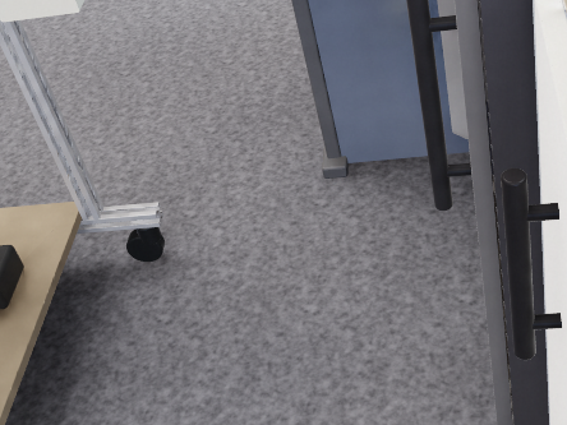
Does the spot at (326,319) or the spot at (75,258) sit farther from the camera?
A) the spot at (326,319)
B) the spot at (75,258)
B)

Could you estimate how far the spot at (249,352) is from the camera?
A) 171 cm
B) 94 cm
B)

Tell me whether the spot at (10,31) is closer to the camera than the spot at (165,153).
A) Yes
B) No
A)

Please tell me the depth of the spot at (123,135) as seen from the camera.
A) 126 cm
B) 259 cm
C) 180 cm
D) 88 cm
A)

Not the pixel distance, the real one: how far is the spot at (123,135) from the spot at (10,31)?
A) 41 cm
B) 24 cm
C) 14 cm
A)

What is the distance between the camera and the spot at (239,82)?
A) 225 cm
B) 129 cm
B)

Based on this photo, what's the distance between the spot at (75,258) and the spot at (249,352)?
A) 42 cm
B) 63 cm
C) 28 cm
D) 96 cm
C)

